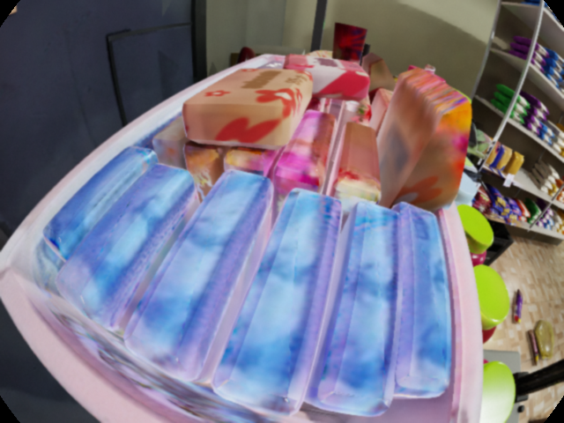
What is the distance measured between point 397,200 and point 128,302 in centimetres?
11.9

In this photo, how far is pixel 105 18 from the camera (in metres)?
0.142

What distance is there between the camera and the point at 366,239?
0.076 meters

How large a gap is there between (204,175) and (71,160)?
197 millimetres

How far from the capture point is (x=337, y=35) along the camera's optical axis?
381 mm

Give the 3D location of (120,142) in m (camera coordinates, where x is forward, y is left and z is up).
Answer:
(0.112, 0.098, 0.042)

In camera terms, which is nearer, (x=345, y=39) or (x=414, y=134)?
(x=414, y=134)

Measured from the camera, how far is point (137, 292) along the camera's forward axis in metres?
0.069

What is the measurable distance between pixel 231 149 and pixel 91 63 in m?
0.235

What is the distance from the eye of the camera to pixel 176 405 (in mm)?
46

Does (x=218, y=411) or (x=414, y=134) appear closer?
(x=218, y=411)

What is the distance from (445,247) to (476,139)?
1.160 metres

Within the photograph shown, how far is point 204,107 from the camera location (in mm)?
90

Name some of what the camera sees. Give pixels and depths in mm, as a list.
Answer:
- beige soap bar (233, 107): 88 mm
- blue soap bar (275, 384): 43 mm

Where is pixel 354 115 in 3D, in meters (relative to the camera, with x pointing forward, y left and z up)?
(0.160, -0.055, 0.073)

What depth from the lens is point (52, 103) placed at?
4.97 inches

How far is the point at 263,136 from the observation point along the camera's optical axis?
0.309 ft

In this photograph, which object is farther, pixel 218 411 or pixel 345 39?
pixel 345 39
